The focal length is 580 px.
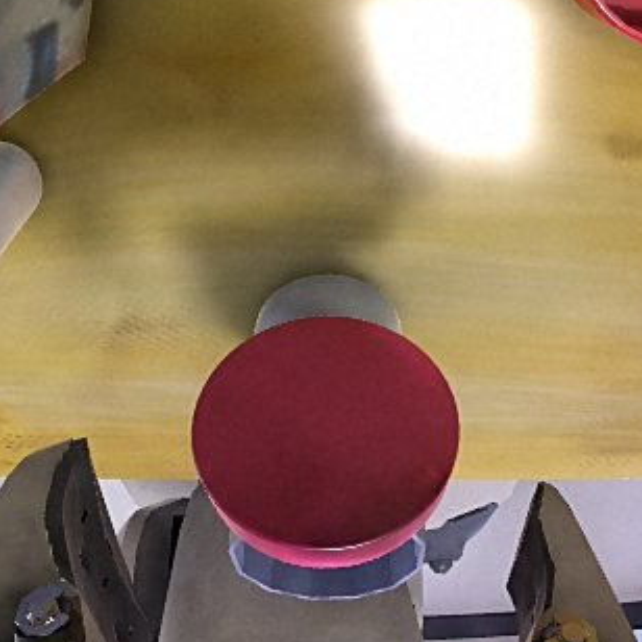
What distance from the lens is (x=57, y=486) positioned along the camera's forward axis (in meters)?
0.08

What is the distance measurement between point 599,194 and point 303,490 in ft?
0.44

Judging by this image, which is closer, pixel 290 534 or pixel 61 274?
pixel 290 534

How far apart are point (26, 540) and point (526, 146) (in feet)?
0.54

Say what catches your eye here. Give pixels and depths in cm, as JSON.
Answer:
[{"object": "small white bottle", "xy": [5, 171], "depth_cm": 15.1}]

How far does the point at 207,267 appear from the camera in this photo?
0.20 metres

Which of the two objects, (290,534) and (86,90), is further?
(86,90)

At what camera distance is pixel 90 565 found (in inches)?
3.65

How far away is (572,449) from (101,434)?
0.23 metres

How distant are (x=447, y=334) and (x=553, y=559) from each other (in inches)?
5.09

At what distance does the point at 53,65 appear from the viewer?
0.13 m

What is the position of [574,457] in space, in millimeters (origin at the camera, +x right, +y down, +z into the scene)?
(125, 63, 261)

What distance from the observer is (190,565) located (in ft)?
1.12

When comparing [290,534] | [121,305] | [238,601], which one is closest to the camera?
[290,534]

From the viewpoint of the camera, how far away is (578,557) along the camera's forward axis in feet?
0.30

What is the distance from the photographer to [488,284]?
0.653 feet

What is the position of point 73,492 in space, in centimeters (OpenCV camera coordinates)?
(-4.1, 2.7, 8.7)

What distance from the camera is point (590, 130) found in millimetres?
160
